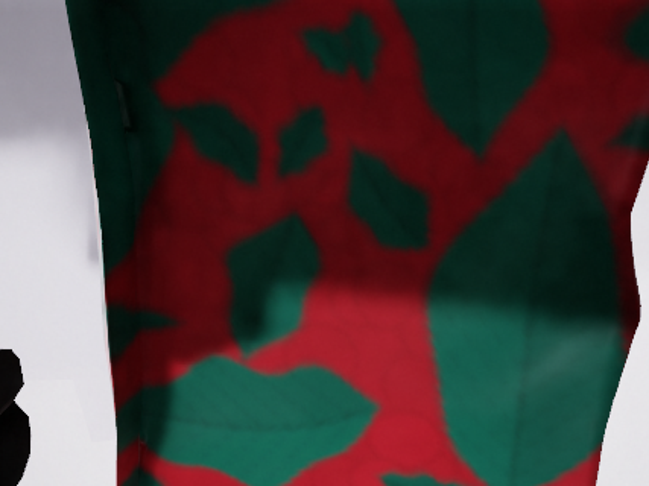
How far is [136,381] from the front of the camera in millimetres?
98

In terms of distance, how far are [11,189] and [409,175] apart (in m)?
0.133

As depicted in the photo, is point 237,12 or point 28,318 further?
point 28,318

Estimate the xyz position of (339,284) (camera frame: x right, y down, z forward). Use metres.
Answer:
(0.002, 0.006, 0.089)

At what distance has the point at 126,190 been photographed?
0.286 feet

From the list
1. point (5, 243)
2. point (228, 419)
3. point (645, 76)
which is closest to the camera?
point (645, 76)

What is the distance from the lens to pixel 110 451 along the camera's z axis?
0.200 meters

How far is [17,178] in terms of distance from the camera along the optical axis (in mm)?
179

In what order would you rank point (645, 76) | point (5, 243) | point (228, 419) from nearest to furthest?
1. point (645, 76)
2. point (228, 419)
3. point (5, 243)

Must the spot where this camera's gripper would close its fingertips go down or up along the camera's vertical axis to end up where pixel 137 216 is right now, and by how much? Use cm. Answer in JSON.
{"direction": "up", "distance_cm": 2.3}

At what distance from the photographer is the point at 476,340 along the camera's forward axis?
8.8 cm

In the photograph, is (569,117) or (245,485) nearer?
(569,117)

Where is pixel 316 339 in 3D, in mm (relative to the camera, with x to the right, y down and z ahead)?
(-1, 13, 92)

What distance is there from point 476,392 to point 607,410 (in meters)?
0.018

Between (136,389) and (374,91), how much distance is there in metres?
0.054

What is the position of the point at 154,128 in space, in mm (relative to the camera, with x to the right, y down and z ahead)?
(-21, -14, 86)

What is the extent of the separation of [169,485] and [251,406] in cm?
2.1

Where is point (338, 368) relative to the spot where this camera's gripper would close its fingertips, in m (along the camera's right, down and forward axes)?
(0.000, -0.002, 0.008)

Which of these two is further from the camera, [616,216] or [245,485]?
[245,485]

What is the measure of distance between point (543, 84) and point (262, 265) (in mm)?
42

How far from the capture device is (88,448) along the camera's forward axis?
0.200m

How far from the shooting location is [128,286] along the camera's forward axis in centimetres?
9.1

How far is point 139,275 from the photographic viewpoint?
92mm

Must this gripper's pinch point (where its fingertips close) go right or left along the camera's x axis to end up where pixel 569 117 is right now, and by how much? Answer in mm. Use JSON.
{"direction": "right", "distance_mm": 27}

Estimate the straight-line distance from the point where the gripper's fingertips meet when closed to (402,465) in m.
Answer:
0.019

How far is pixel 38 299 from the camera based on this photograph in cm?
18.8
